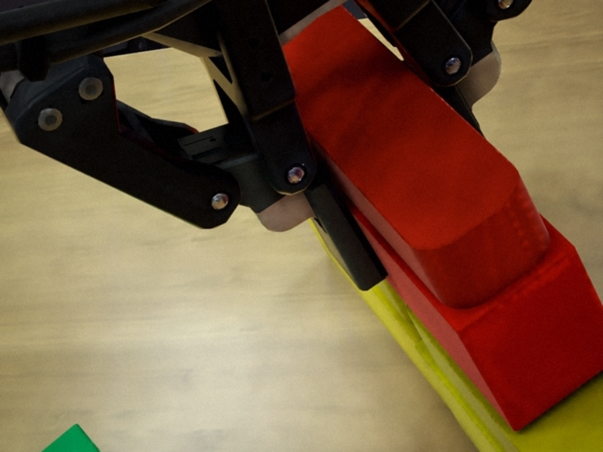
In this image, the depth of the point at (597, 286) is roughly forty-six centimetres.
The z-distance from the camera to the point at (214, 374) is fifty centimetres.
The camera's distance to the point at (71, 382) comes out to fifty-three centimetres.
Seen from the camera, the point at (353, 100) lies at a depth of thirty-seven centimetres.
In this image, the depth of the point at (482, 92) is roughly thirty-eight centimetres.
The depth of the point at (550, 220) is forty-nine centimetres.
